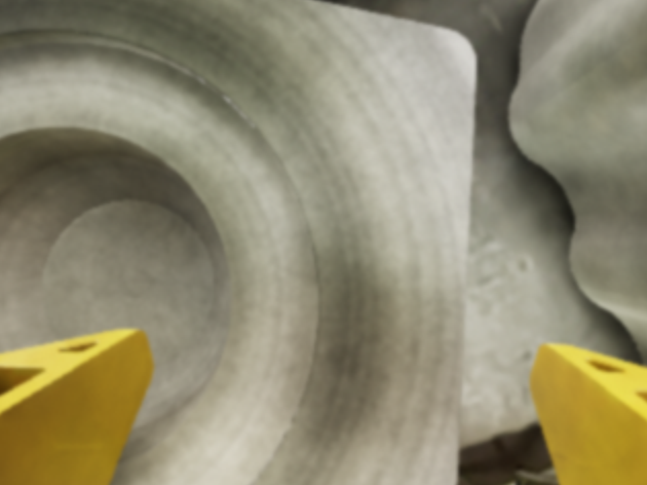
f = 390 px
- In the actual world, pixel (x=144, y=93) is how far from pixel (x=376, y=157)? A rough figure will do.
- Approx. 2 inches.
- In the actual world, pixel (x=265, y=368) is how far from pixel (x=202, y=153)? A rough figure will do.
- Approx. 2 inches.
- In the actual world, pixel (x=629, y=301) is how far from pixel (x=118, y=282)? A rough figure will do.
- Approx. 7 inches.
- What's the depth to pixel (x=376, y=157)? A rough figure will do.
- Approx. 3 inches.
- Work out how far pixel (x=625, y=241) is from the camera's viewpoint. A rough figure will do.
- Approx. 5 inches.
- Which is nearer to the camera, would you say: pixel (x=202, y=153) or pixel (x=629, y=301)?
- Pixel (x=202, y=153).
- Could you estimate how far pixel (x=118, y=282) is from the camera? A rough figure will do.
- Approx. 5 inches.
- How far back from the lens is pixel (x=265, y=368)? A rough figure will do.
- Approx. 4 inches.
